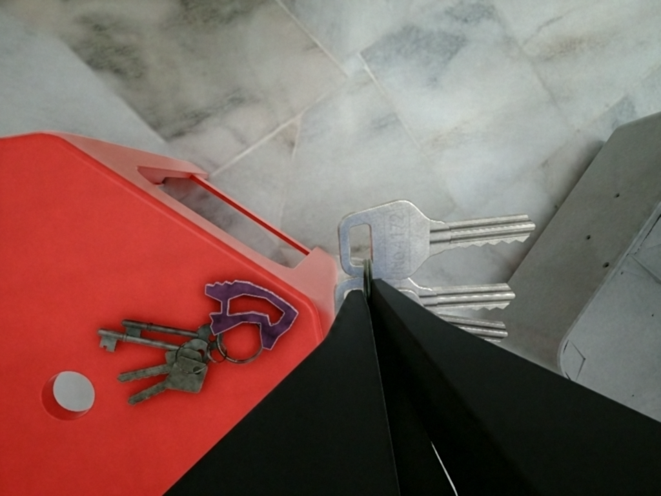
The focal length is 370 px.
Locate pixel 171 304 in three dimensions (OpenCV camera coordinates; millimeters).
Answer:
(-107, 38, 251)

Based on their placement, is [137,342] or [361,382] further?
[137,342]

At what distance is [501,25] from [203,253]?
771 millimetres

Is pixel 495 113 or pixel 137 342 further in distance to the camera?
pixel 495 113

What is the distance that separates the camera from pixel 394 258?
9.8cm

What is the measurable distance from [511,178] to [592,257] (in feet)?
0.833

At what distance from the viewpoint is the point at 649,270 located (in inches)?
19.86

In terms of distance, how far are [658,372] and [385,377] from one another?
630 mm

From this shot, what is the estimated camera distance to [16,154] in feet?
0.778

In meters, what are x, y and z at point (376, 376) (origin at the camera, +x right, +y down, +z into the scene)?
(0.006, 0.015, 0.045)

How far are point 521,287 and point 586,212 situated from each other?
0.159 metres

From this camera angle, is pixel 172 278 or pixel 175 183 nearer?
pixel 172 278

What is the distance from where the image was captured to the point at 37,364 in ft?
0.797

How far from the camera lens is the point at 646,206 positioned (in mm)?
513

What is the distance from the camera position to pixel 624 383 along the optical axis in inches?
19.89

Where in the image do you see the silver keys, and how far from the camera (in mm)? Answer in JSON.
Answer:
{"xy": [396, 223], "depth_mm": 95}

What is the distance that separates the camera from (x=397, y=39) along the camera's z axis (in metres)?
0.708

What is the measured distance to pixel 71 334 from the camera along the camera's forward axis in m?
0.245
